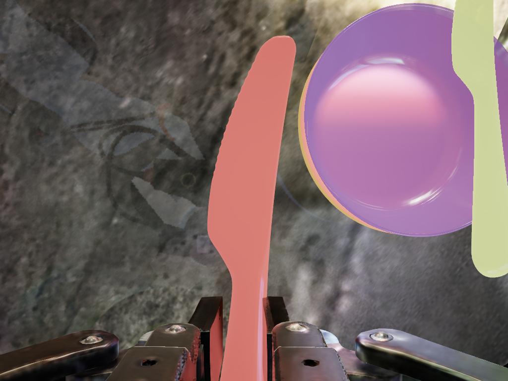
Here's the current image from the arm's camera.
Break down the path from the hand to the green knife at [482, 79] into its three gripper-frame parts. [mm] Leave out the unit. Count right and down and forward as positive. (119, -103, 68)
